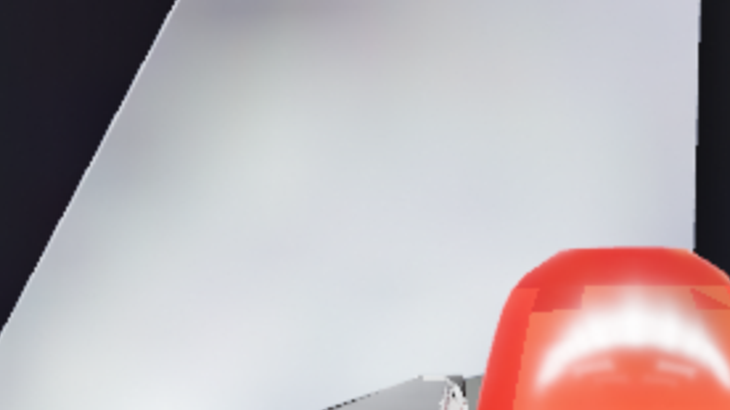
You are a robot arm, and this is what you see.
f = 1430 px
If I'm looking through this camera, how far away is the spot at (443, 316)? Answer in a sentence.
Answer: The camera is 203 mm from the spot at (443, 316).
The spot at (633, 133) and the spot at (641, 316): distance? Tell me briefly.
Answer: 117 mm
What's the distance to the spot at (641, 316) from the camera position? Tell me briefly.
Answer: Estimated at 84 mm.
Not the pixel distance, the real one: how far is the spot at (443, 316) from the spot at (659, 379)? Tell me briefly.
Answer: Roughly 120 mm in a straight line.
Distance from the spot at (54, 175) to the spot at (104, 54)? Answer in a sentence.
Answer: It comes to 18 mm.
